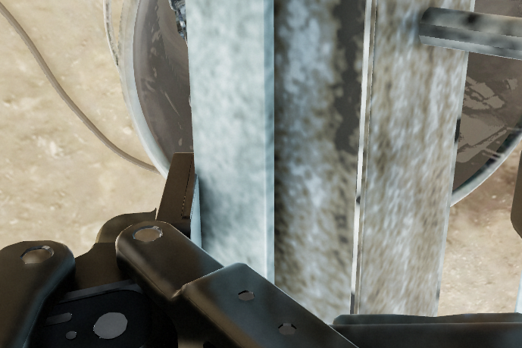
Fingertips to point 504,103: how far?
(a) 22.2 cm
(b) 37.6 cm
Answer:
(b)
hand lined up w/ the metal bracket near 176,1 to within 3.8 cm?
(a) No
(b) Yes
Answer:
(a)
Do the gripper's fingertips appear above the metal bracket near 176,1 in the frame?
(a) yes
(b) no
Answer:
(b)
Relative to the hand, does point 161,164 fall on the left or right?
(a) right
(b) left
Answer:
(b)
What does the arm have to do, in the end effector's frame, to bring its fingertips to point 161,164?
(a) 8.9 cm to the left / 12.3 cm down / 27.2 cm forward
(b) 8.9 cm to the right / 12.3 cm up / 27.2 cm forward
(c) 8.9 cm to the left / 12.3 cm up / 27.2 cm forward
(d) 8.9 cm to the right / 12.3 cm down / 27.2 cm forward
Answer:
(a)
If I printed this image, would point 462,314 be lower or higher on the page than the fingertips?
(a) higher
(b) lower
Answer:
(b)
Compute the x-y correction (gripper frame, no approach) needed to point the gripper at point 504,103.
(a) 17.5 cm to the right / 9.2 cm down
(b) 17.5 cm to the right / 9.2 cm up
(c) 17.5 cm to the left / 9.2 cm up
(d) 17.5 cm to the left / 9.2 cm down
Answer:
(a)
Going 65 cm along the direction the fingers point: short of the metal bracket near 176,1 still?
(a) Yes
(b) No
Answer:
(b)
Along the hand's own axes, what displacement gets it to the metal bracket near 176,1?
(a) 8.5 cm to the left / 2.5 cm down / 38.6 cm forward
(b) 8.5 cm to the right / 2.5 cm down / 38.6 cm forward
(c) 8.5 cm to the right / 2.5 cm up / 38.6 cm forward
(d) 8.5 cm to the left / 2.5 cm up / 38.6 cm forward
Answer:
(a)
